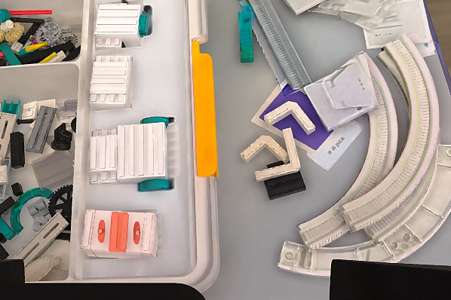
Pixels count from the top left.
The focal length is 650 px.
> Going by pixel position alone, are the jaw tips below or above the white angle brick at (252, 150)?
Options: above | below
below
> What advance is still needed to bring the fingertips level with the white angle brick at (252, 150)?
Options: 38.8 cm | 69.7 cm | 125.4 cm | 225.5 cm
38.8 cm
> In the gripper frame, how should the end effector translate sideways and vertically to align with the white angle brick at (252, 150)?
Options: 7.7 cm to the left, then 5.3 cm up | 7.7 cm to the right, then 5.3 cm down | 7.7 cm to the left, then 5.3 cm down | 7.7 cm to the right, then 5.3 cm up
7.7 cm to the right, then 5.3 cm down
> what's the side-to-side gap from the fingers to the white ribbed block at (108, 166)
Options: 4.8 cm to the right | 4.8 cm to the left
4.8 cm to the left
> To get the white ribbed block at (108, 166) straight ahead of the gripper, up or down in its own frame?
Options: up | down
down
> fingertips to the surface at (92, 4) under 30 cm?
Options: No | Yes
No
